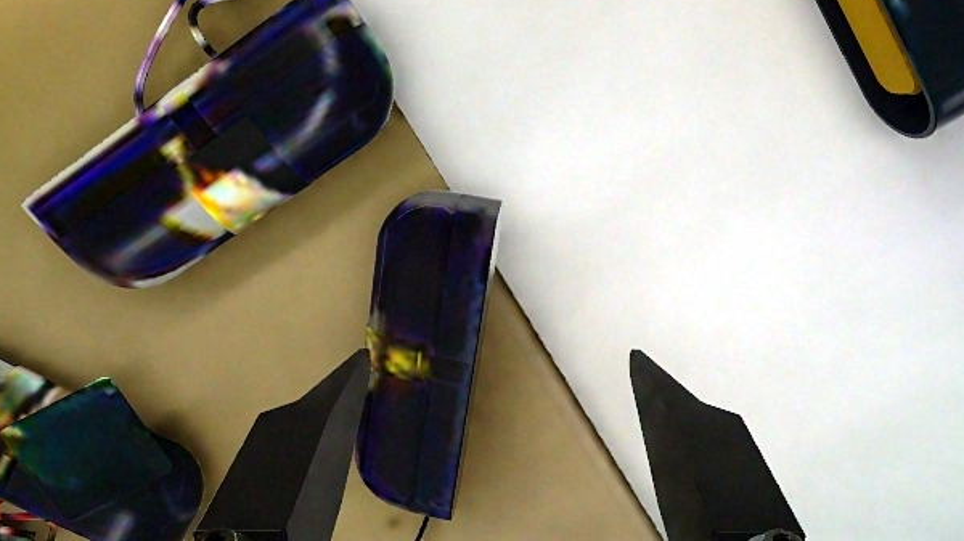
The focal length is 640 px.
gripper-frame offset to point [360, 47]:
4 cm left; 6 cm up; 4 cm forward.
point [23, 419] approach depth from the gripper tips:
2 cm.
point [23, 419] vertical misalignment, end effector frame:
4 cm down.
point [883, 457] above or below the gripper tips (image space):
Below.
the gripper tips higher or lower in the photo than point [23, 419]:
Higher.
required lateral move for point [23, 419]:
Left.
